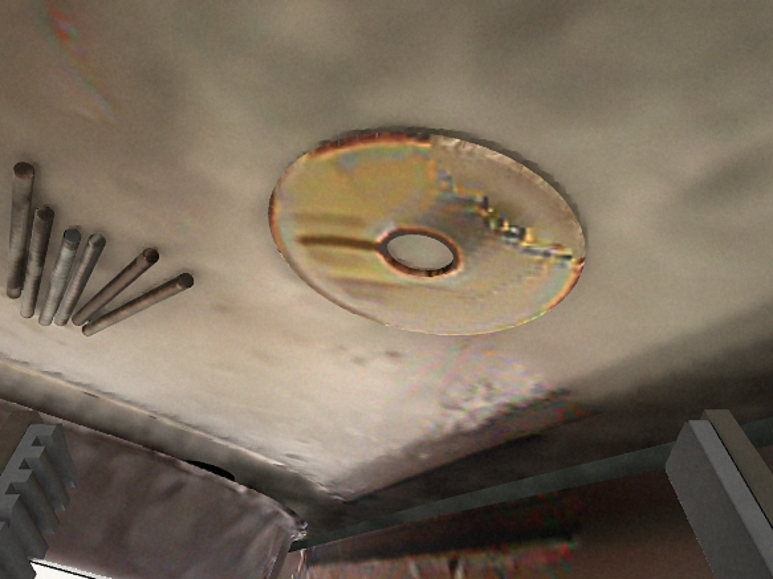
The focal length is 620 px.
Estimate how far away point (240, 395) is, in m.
0.25
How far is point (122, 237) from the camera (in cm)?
16.5
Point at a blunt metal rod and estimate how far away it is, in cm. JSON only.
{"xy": [27, 171], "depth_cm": 14.3}
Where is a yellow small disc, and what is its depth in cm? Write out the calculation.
Pixel: (480, 225)
Endpoints: (269, 201), (584, 264)
Apparent span = sqrt((584 - 269)^2 + (264 - 201)^2) = 321 px
Actual span: about 6.9 cm
Depth = focal length * actual span / apparent span = 620 * 6.9 / 321 = 13.3 cm
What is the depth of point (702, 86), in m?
0.09
